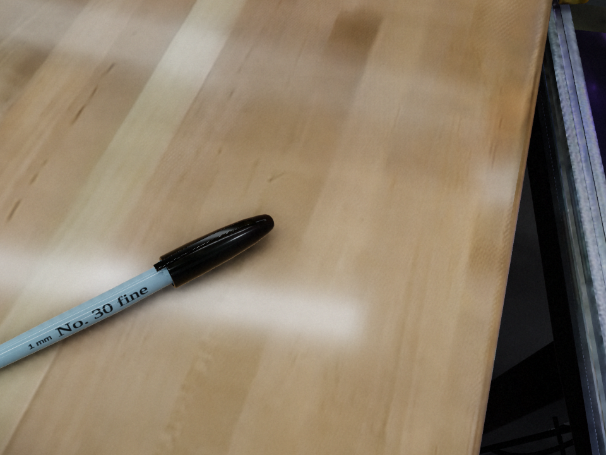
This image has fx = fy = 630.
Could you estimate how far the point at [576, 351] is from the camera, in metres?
about 0.432 meters
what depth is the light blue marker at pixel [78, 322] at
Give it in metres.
about 0.254 meters
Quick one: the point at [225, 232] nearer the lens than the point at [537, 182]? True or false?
true
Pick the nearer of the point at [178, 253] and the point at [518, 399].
the point at [178, 253]
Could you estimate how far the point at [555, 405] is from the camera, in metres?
about 0.667 meters
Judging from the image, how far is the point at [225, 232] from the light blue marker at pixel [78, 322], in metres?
about 0.070 meters
